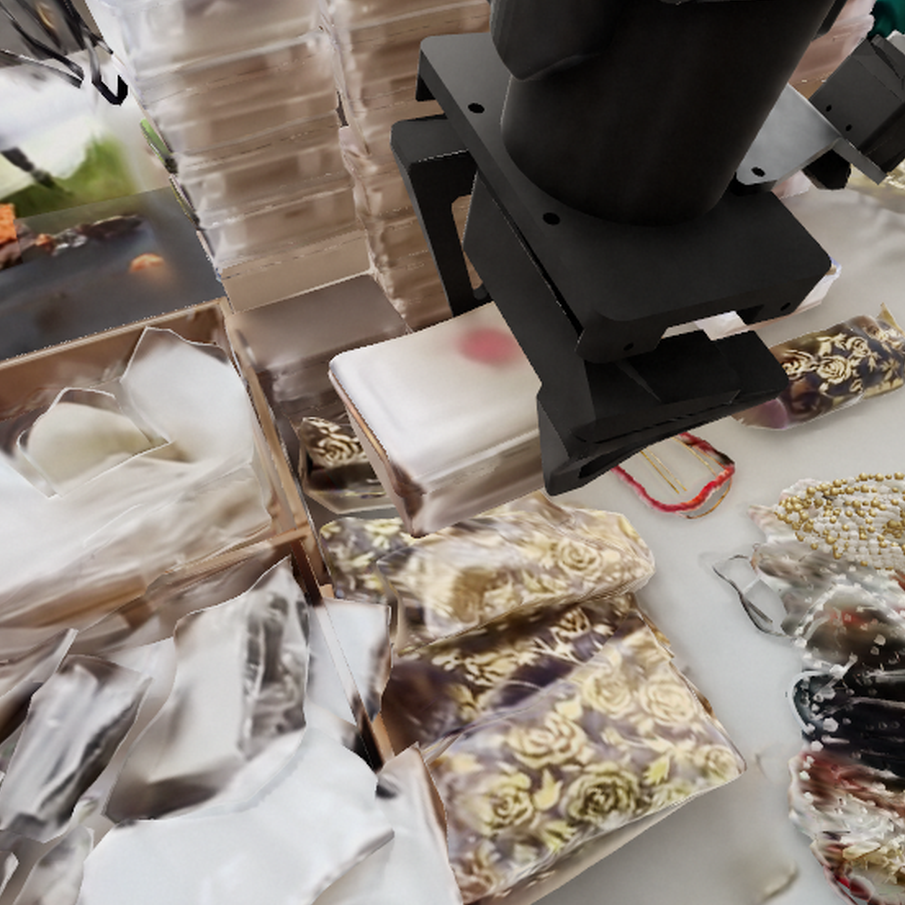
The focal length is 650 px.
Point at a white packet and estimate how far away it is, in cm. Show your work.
Position in the image: (223, 722)
Edges: (186, 814), (289, 555)
Apparent size = sqrt((289 - 186)^2 + (814 - 555)^2) = 279 px
Physical size: about 11.5 cm
Depth = focal length * physical size / apparent size = 650 * 11.5 / 279 = 26.8 cm
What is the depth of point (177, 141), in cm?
35.2
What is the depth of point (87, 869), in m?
0.236
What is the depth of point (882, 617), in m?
0.316
